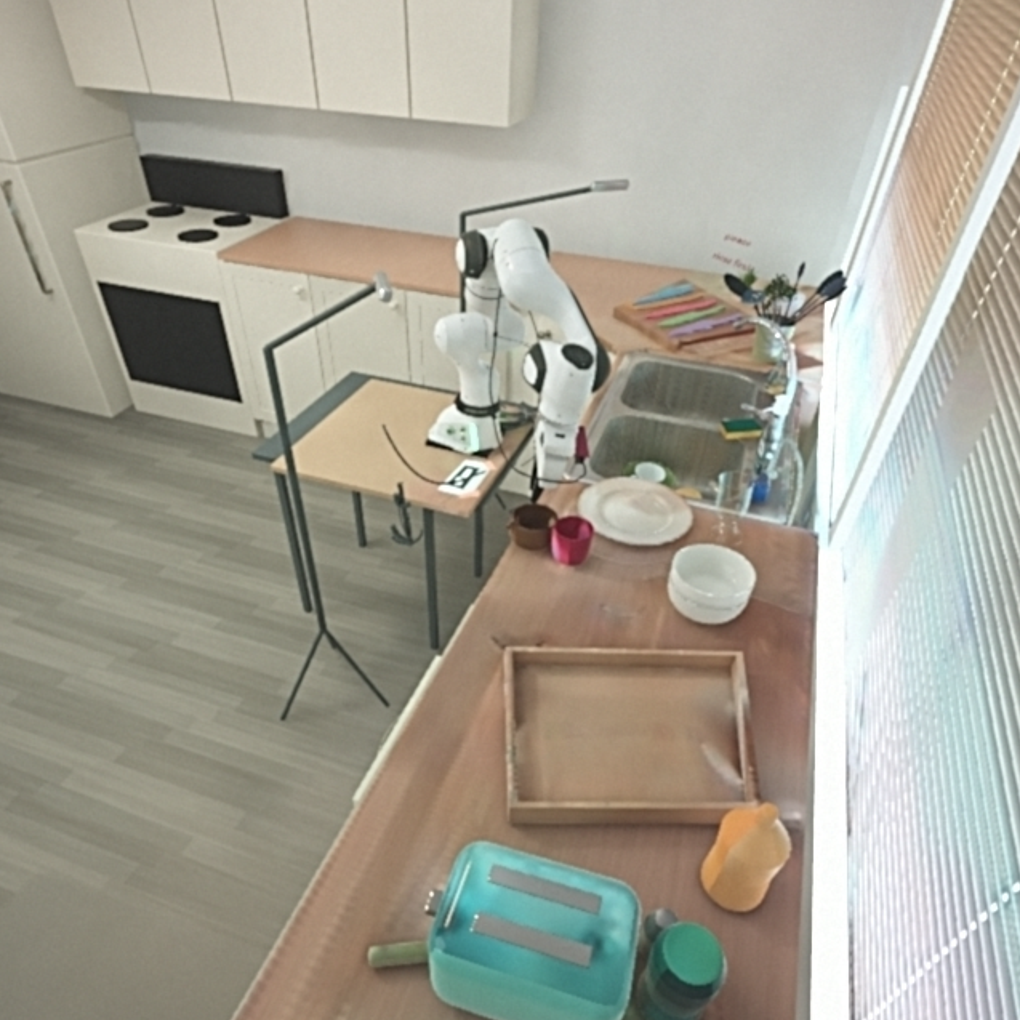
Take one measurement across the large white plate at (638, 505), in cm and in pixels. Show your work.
Real size ≈ 26.9 cm
Opposite edges: (578, 510), (691, 510)
Size in pixels = 691 − 578 = 113 px
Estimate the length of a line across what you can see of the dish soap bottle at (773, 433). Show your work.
Real size ≈ 26.1 cm
Opposite edges: (754, 501), (784, 395)
Size in pixels = √((784 − 754)² + (501 − 395)²) = 110 px
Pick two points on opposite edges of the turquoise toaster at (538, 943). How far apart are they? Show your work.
Real size ≈ 25.5 cm
Opposite edges: (426, 906), (632, 975)
Size in pixels = √((632 − 426)² + (975 − 906)²) = 217 px
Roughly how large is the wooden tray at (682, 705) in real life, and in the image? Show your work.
Real size ≈ 40.4 cm
Opposite edges: (506, 734), (752, 734)
Size in pixels = 752 − 506 = 246 px
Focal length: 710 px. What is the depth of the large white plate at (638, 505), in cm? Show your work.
Depth = focal length × real size / size in pixels = 710 × 26.9 / 113 = 169.0 cm
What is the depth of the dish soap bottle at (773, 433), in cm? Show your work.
Depth = focal length × real size / size in pixels = 710 × 26.1 / 110 = 168.5 cm
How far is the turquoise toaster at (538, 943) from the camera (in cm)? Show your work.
Depth = focal length × real size / size in pixels = 710 × 25.5 / 217 = 83.4 cm
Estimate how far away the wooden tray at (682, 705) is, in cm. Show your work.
Depth = focal length × real size / size in pixels = 710 × 40.4 / 246 = 116.6 cm
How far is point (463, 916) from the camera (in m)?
0.811
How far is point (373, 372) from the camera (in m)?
3.160
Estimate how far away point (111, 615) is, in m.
2.661
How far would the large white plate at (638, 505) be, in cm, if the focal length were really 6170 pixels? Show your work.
Depth = focal length × real size / size in pixels = 6170 × 26.9 / 113 = 1468.8 cm
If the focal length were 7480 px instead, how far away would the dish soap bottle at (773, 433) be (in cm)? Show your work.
Depth = focal length × real size / size in pixels = 7480 × 26.1 / 110 = 1774.8 cm
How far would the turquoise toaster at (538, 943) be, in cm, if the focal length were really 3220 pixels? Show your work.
Depth = focal length × real size / size in pixels = 3220 × 25.5 / 217 = 378.4 cm
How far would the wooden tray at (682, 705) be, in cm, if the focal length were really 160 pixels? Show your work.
Depth = focal length × real size / size in pixels = 160 × 40.4 / 246 = 26.3 cm
